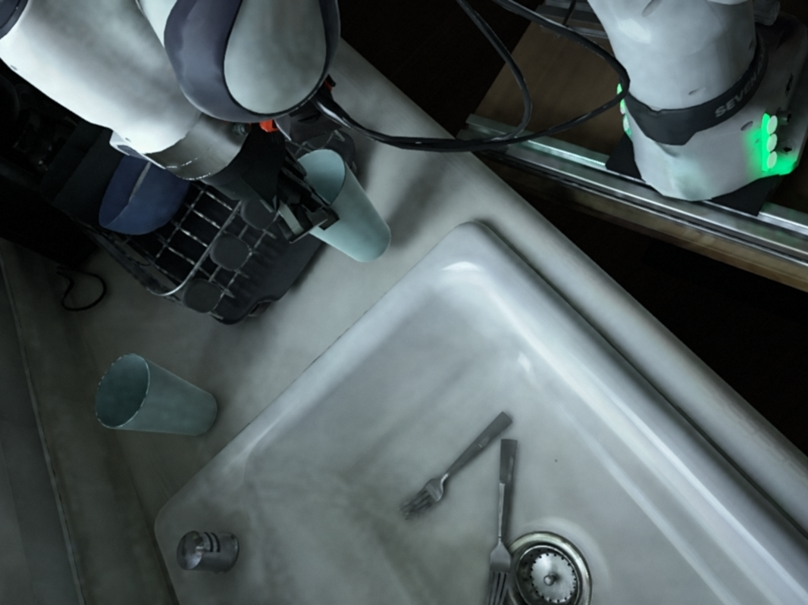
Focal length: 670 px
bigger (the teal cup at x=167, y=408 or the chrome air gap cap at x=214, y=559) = The teal cup.
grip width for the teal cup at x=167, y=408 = 3 in.
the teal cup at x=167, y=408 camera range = 31 in.
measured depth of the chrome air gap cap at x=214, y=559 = 29 in.
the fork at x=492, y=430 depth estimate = 34 in.
